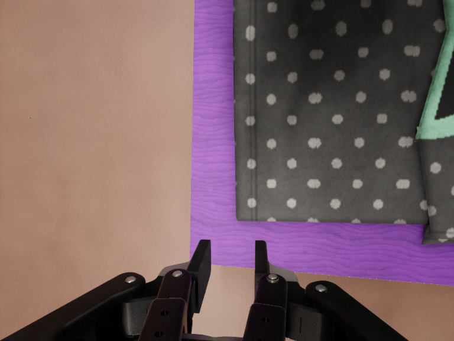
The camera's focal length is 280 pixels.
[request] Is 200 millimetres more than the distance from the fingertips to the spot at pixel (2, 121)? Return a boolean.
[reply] false
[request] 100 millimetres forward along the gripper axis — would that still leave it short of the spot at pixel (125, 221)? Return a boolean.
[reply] true
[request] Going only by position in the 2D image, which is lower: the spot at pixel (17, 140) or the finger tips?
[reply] The finger tips are lower in the 2D image.
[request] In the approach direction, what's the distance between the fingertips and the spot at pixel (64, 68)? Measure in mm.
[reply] About 216 millimetres along the axis.
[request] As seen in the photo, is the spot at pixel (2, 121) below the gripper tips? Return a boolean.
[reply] False.
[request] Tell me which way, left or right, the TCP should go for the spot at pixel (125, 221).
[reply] left
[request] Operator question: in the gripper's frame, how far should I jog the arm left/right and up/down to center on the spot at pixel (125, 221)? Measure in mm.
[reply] The gripper should go 166 millimetres left and 61 millimetres down.
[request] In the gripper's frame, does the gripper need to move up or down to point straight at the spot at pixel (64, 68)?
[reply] In the tool frame, pointing straight at the spot at pixel (64, 68) requires the gripper to move up.
